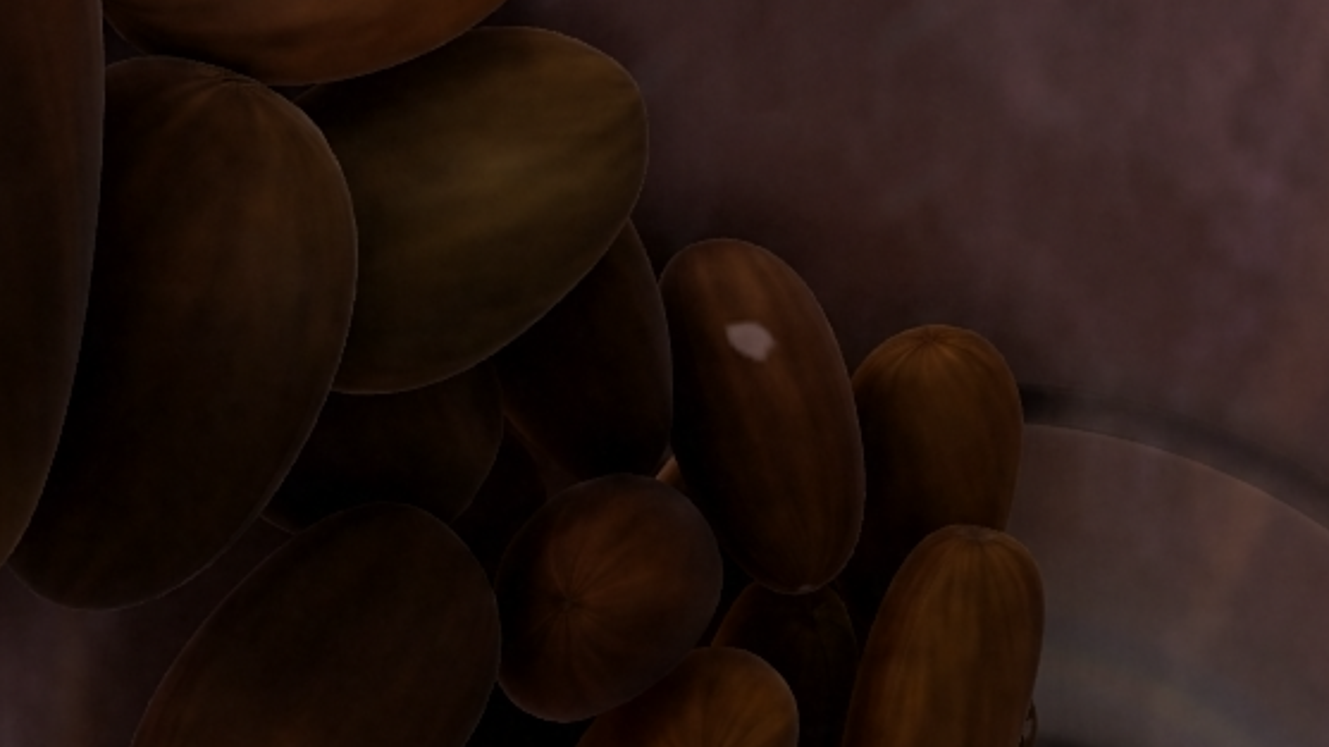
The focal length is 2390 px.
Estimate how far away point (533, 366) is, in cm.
10.7
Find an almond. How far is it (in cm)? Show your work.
Position in the image: (795, 528)
Edges: (725, 239), (796, 593)
Size in the image = sqrt((796 - 725)**2 + (593 - 239)**2) = 361 px
Real size ~ 1.9 cm
Depth = focal length * real size / size in the image = 2390 * 1.9 / 361 = 12.6 cm
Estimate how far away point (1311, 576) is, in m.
0.150
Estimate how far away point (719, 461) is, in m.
0.116
